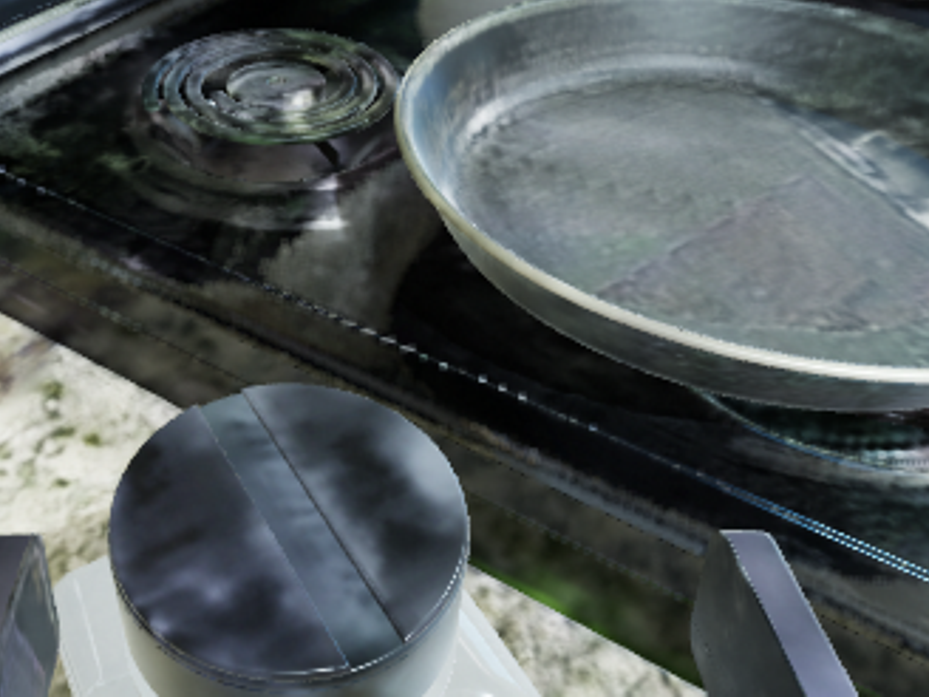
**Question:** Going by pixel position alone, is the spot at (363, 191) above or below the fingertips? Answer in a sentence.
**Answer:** The spot at (363, 191) appears above the fingertips in the picture.

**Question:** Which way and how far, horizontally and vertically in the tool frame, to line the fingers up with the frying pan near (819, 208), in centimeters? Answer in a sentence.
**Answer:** The sideways and vertical offset from the gripper's axis to the frying pan near (819, 208) is 19.2 centimeters to the right and 6.7 centimeters down.

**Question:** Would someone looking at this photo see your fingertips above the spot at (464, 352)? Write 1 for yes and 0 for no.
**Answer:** 0.

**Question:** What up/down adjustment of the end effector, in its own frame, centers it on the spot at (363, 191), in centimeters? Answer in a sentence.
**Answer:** The up/down offset of the spot at (363, 191) from the tool axis, in the gripper's own frame, is 8.0 centimeters down.

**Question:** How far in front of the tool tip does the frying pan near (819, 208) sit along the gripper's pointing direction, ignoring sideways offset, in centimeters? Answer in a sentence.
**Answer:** The approach depth from the fingertips to the frying pan near (819, 208) is about 25.0 centimeters.

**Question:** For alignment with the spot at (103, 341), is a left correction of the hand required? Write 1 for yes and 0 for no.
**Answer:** 1

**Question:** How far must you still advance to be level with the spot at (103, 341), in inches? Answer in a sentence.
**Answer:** Only counting the approach direction, the spot at (103, 341) is forward of the fingertip plane by 9.5 inches.

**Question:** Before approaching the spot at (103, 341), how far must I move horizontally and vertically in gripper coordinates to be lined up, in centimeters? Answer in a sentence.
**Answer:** In the gripper's frame, pointing the fingers straight at the spot at (103, 341) calls for a shift of 9.8 centimeters to the left and 12.4 centimeters down.

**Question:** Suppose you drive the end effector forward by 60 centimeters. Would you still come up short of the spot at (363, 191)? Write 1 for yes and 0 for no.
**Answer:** 0

